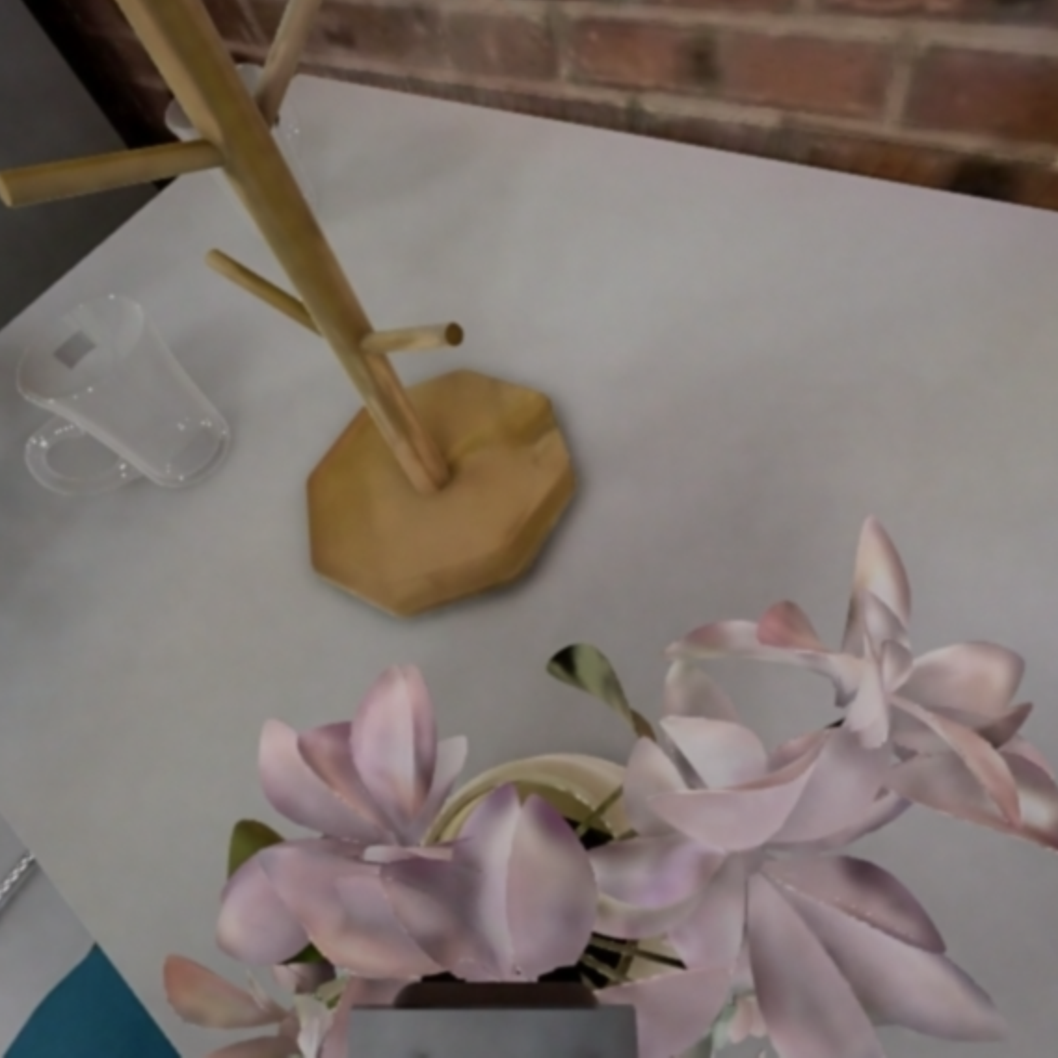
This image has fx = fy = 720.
<question>Which one is farther, camera-wise: the clear mug located at (x=121, y=398) or the pink artificial flower bouquet?
A) the pink artificial flower bouquet
B) the clear mug</question>
<answer>B</answer>
<question>For a two-finger grasp, how wide is the clear mug located at (x=121, y=398)?
A) 10.1 centimetres
B) 19.5 centimetres
C) 5.3 centimetres
D) 2.7 centimetres</question>
<answer>A</answer>
<question>Give the depth of the wooden mug tree relative to the camera.
A) 24.3 centimetres
B) 66.6 centimetres
C) 110.5 centimetres
D) 40.2 centimetres</question>
<answer>D</answer>
